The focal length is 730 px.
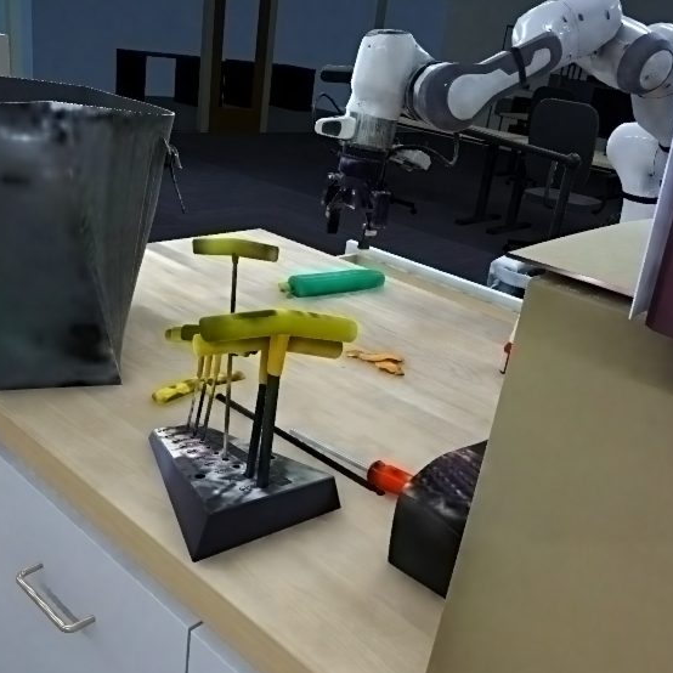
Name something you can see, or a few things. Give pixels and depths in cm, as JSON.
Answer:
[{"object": "green squeeze bottle", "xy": [303, 286], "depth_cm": 121.8}, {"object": "red screwdriver", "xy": [380, 475], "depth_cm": 72.3}]

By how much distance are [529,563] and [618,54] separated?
3.760 feet

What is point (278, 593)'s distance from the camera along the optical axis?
57.7 cm

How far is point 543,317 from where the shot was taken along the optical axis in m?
0.33

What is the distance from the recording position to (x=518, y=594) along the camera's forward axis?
1.209 ft

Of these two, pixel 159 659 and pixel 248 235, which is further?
pixel 248 235

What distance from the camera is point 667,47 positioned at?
1232mm

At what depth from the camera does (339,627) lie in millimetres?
552

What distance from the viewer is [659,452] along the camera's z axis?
1.000 ft

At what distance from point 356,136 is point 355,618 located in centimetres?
80.8

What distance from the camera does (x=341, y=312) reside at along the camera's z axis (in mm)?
1188

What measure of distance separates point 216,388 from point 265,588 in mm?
348

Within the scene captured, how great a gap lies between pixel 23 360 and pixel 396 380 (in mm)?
459

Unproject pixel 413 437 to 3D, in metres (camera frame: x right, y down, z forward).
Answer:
(0.088, 0.116, 0.836)

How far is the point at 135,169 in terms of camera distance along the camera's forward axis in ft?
2.81

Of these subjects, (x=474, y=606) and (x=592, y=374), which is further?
(x=474, y=606)

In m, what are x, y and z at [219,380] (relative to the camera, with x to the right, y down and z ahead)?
(-0.144, 0.054, 0.895)

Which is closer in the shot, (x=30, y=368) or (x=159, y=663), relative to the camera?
(x=159, y=663)
